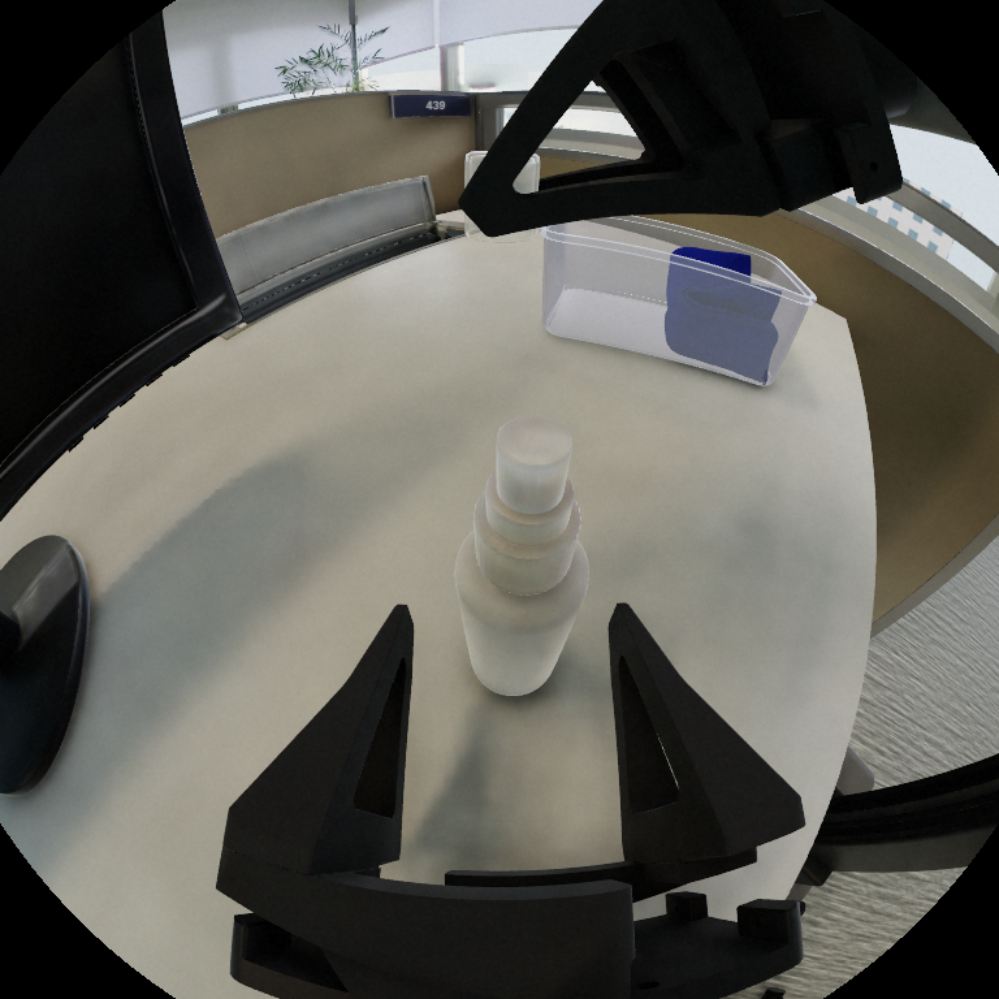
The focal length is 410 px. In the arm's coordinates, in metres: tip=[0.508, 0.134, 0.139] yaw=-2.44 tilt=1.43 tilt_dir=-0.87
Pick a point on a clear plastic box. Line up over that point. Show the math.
Clear plastic box: at (661, 290)
Where the gripper would land: (508, 667)
Gap right in the picture ≈ 0.120 m
Gap up in the picture ≈ 0.248 m
Picture right, in the arm's axes = (cos(yaw), sin(yaw)) = (cos(-2.44), sin(-2.44)) = (-0.764, -0.645)
Picture up, in the arm's axes = (-sin(yaw), cos(yaw)) = (0.645, -0.764)
Move = gap right × picture right + gap up × picture up = 0.120 × (-0.764, -0.645) + 0.248 × (0.645, -0.764) = (0.068, -0.267) m
Goal = tip + move = (0.508, 0.134) + (0.068, -0.267) = (0.576, -0.133) m
Distance to move = √(0.068² + (-0.267)²) = 0.276 m
Lined up to begin with (within 0.02 m)? 0.276 ≥ 0.02, so no
